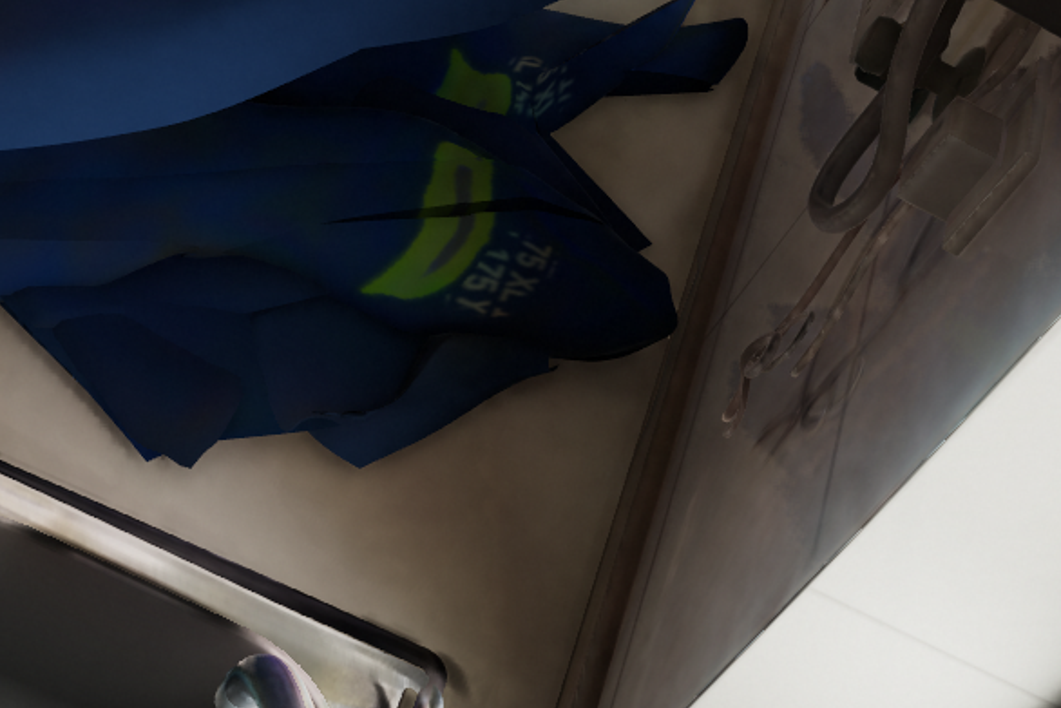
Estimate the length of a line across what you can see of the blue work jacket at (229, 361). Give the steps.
Physical span ≈ 35.4 cm
Opposite edges: (56, 361), (548, 361)
Span in pixels = 548 − 56 = 492 px
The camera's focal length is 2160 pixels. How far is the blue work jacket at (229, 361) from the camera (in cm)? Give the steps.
Depth = focal length × physical span ÷ span in pixels = 2160 × 35.4 ÷ 492 = 155.4 cm
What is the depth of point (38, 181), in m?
1.461
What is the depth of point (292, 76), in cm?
144.4
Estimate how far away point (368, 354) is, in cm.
156.2
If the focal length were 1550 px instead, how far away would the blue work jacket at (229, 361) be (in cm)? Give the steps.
Depth = focal length × physical span ÷ span in pixels = 1550 × 35.4 ÷ 492 = 111.5 cm
